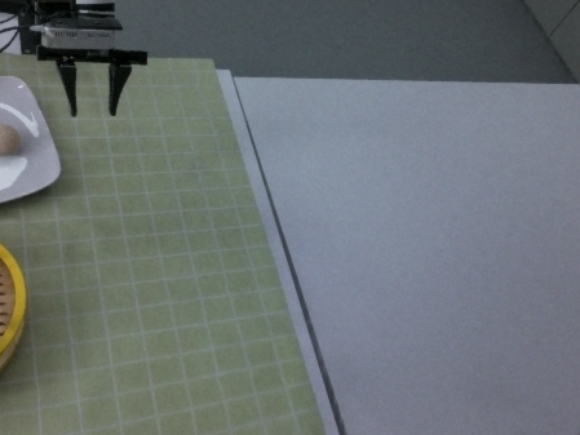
What distance separates the surface at (75, 260) from the camera in m? Number only.
0.953
the depth at the surface at (225, 350) in m? Number only.
0.953
Can you tell how far the surface at (237, 161) is from the camera in m? Number only.
1.151
